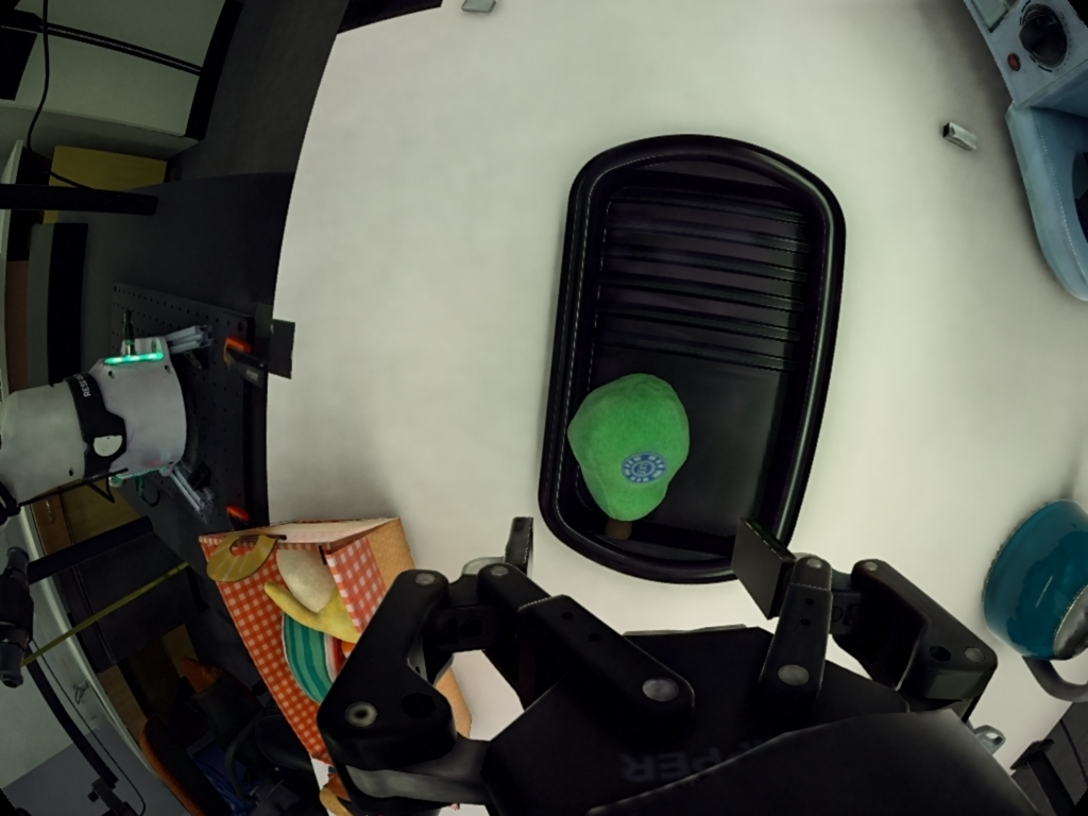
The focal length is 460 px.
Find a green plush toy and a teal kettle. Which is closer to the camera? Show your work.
Green plush toy: pixel (634, 422), depth ≈ 21.1 cm
Teal kettle: pixel (1034, 577), depth ≈ 16.2 cm
Compare the depths: 16.2 < 21.1
Closer: teal kettle
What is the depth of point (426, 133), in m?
0.281
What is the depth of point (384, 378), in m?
0.325
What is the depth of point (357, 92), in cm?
29.2
